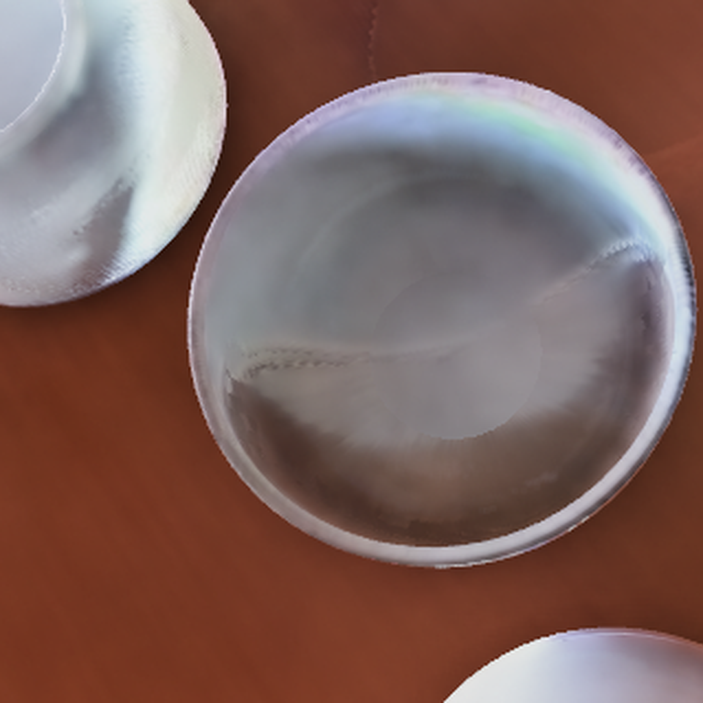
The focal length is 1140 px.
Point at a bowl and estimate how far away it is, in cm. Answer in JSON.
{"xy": [462, 411], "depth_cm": 29.3}
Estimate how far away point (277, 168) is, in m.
0.27
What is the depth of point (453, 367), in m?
0.30
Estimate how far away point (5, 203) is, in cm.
29.3
